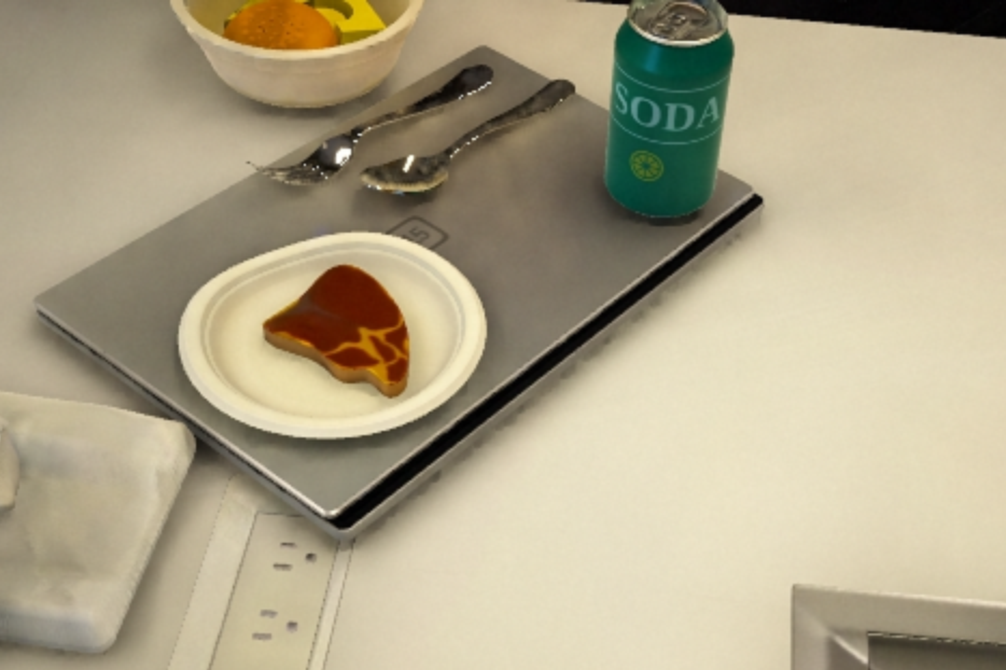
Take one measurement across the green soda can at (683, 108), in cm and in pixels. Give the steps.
True size ≈ 6.4 cm
Edges: (609, 103), (725, 111)
Apparent size = sqrt((725 - 609)^2 + (111 - 103)^2) = 116 px
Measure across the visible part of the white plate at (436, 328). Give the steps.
True size ≈ 15.1 cm
Edges: (187, 375), (480, 301)
Apparent size = sqrt((480 - 187)^2 + (375 - 301)^2) = 302 px
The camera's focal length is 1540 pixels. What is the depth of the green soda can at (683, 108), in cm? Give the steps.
Depth = focal length * true size / apparent size = 1540 * 6.4 / 116 = 85.0 cm
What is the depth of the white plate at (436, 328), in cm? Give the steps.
Depth = focal length * true size / apparent size = 1540 * 15.1 / 302 = 77.0 cm
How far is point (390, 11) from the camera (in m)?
1.009
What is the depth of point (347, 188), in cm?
88.7
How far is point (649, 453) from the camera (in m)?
0.789
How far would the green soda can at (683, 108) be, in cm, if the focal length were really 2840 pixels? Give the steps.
Depth = focal length * true size / apparent size = 2840 * 6.4 / 116 = 156.7 cm
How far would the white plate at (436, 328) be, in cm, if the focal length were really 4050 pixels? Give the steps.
Depth = focal length * true size / apparent size = 4050 * 15.1 / 302 = 202.5 cm
